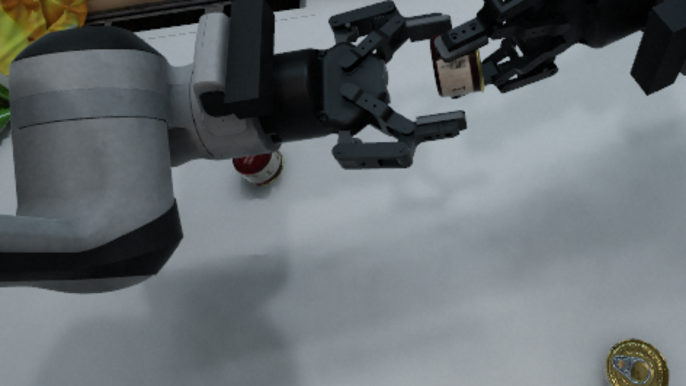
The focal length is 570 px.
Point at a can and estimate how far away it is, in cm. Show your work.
Pixel: (461, 70)
Opposite edges: (433, 67), (480, 60)
Size in the image = √((480 - 433)² + (67 - 60)²) = 48 px
Real size ≈ 3.7 cm
Distance = focal length × real size / size in the image = 570 × 3.7 / 48 = 43.9 cm
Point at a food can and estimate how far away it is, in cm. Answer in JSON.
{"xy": [643, 382], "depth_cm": 50.0}
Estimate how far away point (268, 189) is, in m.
0.69
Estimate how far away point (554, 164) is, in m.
0.64
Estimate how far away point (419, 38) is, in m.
0.49
